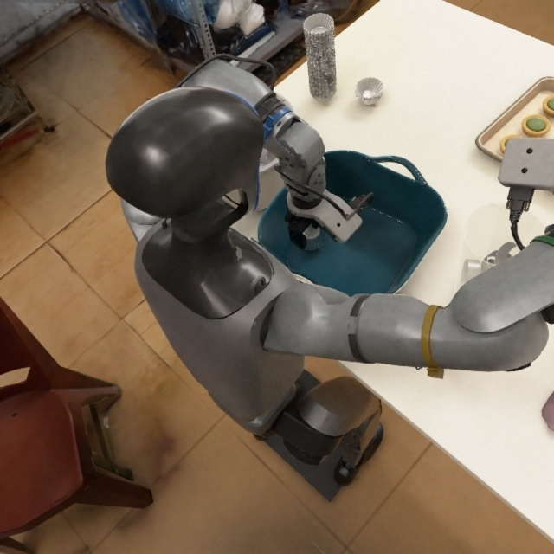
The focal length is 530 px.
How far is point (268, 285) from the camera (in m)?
0.557
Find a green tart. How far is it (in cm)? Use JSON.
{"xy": [538, 125], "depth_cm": 94.9}
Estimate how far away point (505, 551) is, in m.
1.343
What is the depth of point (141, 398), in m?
1.670
